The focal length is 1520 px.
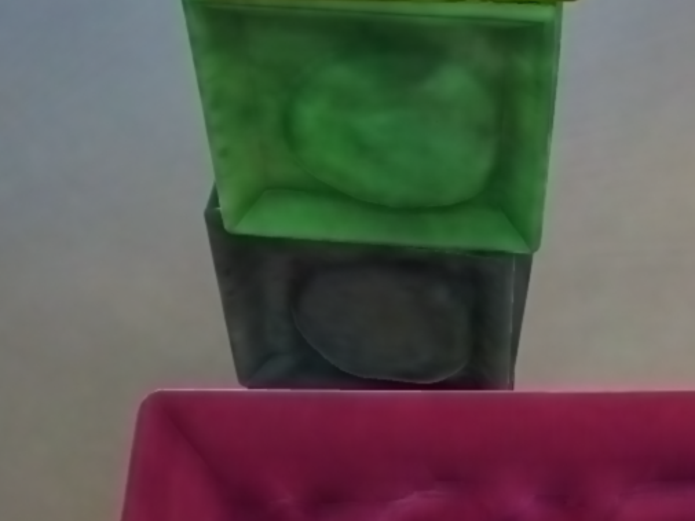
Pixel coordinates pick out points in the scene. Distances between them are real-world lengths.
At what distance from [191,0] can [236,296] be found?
0.246 feet

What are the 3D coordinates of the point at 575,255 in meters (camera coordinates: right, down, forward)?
(0.071, -0.002, 0.466)

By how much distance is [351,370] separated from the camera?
29.6cm

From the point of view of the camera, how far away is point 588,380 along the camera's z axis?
436 mm

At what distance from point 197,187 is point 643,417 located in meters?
0.393

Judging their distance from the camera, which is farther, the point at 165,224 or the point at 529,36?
the point at 165,224

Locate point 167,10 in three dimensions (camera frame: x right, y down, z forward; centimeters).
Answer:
(-6.3, -8.8, 54.9)

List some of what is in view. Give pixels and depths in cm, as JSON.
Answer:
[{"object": "green block", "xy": [387, 91], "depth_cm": 23.3}]

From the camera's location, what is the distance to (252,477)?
0.364 ft

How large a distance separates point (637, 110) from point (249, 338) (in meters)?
0.247

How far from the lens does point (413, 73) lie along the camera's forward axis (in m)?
0.230

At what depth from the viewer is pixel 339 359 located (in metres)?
0.293

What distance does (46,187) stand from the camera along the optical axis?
49.8 centimetres

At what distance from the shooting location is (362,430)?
11.0 centimetres

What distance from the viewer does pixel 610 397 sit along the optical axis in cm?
10.9

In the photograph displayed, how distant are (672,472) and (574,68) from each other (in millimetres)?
422
